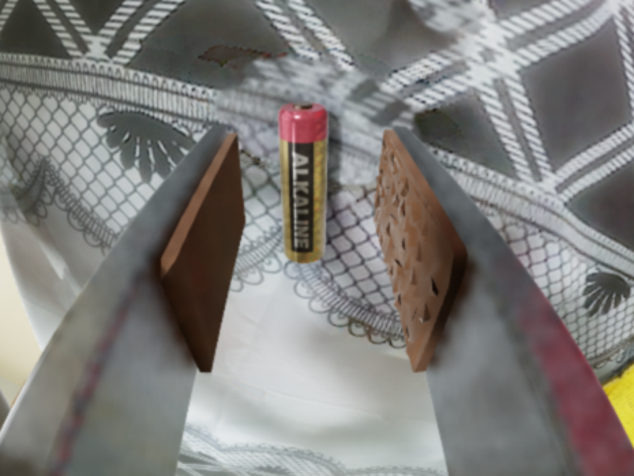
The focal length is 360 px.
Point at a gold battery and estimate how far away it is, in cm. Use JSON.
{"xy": [303, 229], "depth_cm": 10.9}
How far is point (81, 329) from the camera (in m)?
0.03
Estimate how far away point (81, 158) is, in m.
0.12
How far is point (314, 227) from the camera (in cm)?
10.9
